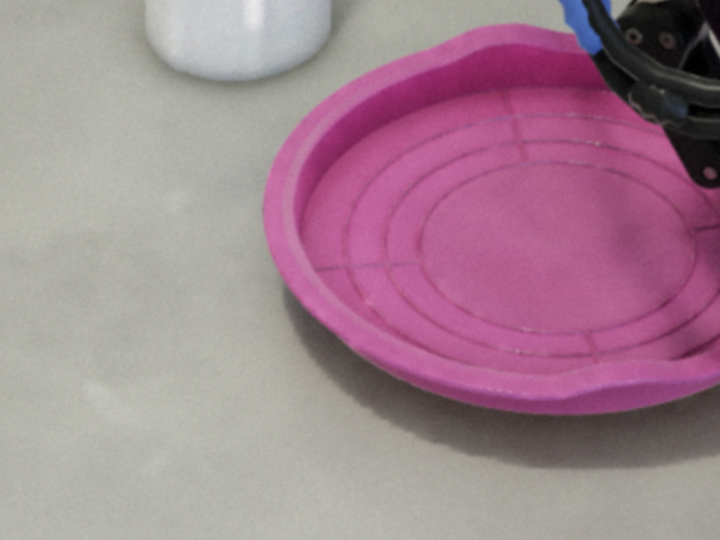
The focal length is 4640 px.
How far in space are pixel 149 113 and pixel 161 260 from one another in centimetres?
7.5

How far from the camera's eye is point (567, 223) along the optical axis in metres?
1.42

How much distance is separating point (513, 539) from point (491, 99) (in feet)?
0.60

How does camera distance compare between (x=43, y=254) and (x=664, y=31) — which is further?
(x=43, y=254)

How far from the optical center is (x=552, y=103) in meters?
1.46

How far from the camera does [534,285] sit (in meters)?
1.39

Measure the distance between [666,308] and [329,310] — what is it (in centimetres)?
10.3

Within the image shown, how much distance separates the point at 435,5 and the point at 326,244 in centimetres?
15.8

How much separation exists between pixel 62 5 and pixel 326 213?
0.16 meters

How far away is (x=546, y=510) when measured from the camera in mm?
1341

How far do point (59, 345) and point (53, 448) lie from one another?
0.05 meters

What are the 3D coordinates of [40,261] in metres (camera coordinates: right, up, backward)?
(-0.098, 0.003, -1.425)

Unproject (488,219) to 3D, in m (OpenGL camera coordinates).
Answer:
(0.039, 0.015, -1.416)

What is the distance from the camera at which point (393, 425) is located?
1.37m

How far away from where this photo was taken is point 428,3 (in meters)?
1.53

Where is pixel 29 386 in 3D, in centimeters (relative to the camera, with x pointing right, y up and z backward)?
(-9.8, -3.5, -137.9)

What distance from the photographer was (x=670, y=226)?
1.41 m

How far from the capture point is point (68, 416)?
1.37 meters

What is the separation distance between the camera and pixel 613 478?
135.2 centimetres
